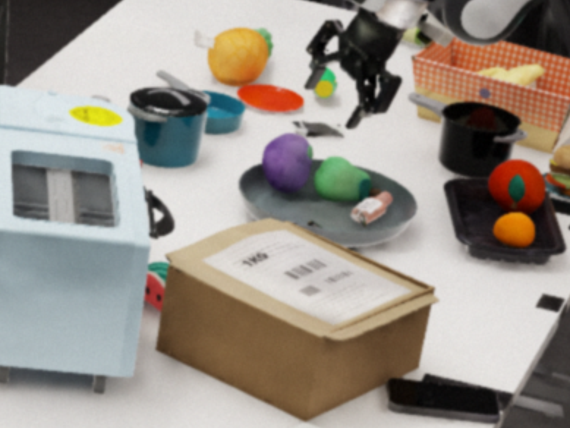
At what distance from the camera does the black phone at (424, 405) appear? 3.53 meters
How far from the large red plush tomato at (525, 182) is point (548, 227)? 0.08 meters
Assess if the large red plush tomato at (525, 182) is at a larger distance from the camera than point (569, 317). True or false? false
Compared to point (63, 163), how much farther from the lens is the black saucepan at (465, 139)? 0.63 meters
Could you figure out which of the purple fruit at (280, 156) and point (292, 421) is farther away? the purple fruit at (280, 156)
